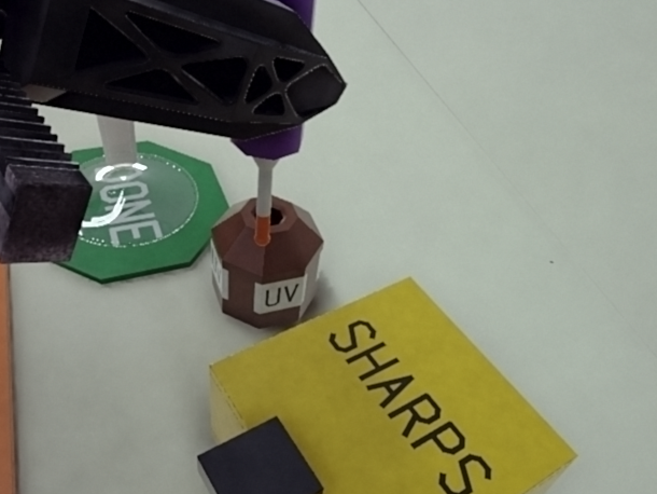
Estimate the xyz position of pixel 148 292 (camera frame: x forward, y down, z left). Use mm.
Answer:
(276, 21, 80)

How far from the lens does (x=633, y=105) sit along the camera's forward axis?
0.446 m

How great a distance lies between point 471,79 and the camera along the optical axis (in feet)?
1.462

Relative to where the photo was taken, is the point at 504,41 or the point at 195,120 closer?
the point at 195,120

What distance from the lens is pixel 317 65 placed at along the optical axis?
0.452ft

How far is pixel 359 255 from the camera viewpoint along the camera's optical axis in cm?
30.9

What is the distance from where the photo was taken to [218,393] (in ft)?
0.658

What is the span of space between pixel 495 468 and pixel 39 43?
0.532 ft

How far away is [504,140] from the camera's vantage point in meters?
0.396

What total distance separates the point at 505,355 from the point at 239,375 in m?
0.132

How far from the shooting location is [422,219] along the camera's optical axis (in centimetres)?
33.3

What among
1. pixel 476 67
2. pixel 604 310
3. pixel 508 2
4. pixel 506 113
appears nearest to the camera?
pixel 604 310

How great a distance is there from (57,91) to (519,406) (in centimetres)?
16.5

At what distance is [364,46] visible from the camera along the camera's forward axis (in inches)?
18.14

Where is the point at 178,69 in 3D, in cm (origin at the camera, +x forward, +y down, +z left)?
(10.9, -3.1, 2.6)

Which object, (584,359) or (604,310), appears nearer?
(584,359)

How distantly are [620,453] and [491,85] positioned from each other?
0.275m
